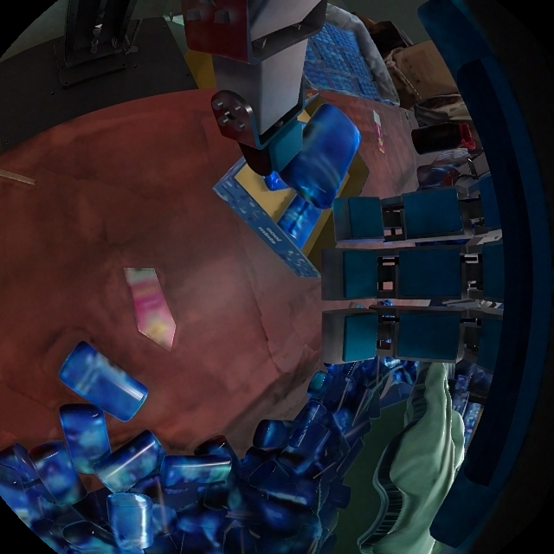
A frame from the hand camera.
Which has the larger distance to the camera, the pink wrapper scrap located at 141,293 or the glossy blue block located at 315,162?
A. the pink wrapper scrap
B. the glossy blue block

A

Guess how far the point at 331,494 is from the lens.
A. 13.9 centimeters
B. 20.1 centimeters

B

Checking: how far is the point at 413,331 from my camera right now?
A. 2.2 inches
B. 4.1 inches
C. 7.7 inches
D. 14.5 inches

B

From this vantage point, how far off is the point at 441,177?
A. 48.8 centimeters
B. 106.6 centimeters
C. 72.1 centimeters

A

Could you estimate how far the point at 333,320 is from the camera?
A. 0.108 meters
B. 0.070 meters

A

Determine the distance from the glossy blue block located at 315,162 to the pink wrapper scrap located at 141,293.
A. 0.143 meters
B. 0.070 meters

A

